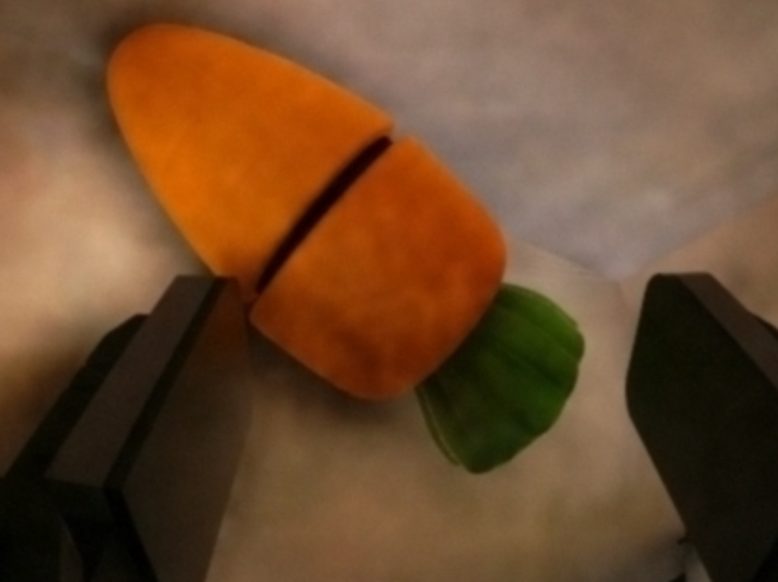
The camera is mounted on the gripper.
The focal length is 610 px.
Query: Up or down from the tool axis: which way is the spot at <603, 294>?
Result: down
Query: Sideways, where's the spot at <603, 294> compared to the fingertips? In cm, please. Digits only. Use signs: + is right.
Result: 7
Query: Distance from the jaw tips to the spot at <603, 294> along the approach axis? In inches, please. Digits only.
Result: 5
